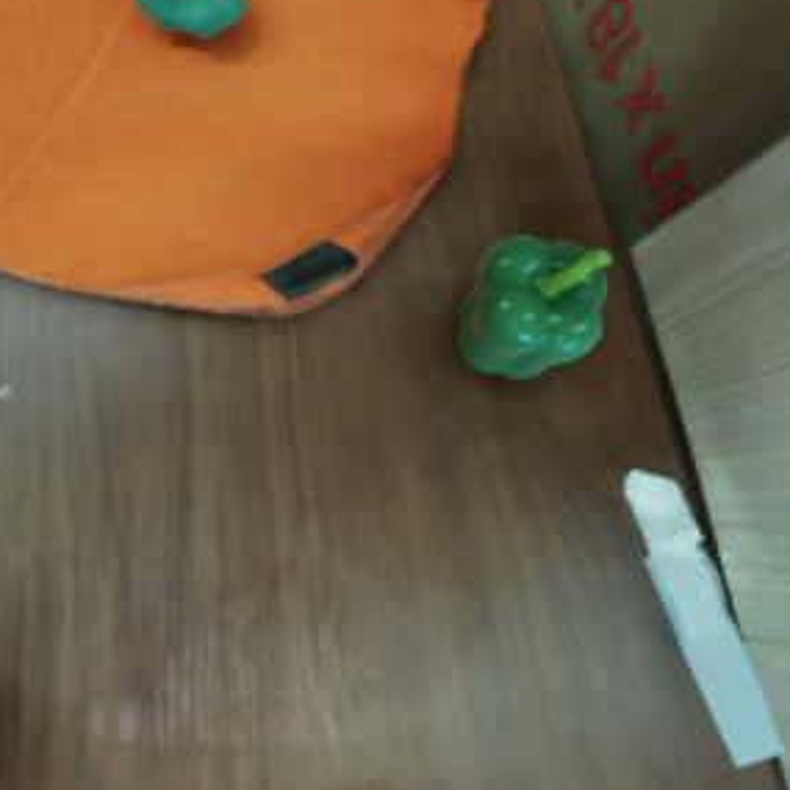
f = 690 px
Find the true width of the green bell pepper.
2.0 inches
